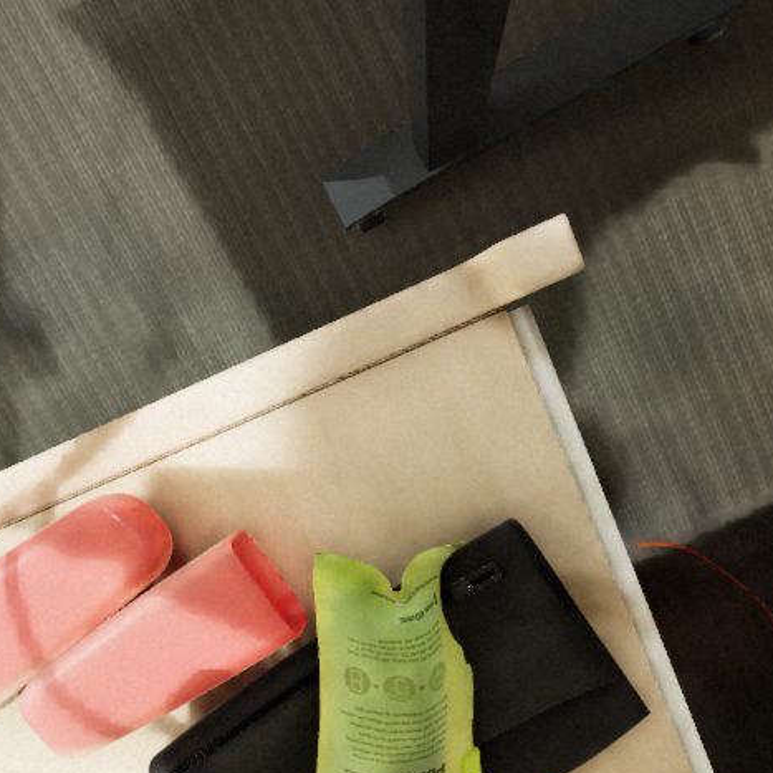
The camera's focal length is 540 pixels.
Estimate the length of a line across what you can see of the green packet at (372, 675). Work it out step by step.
Physical size ≈ 5.5 cm
Edge pixels: (319, 679), (471, 670)
Apparent size = sqrt((471 - 319)^2 + (679 - 670)^2) = 152 px
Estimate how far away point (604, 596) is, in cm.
21.0
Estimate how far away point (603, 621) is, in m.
0.212
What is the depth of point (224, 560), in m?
0.188
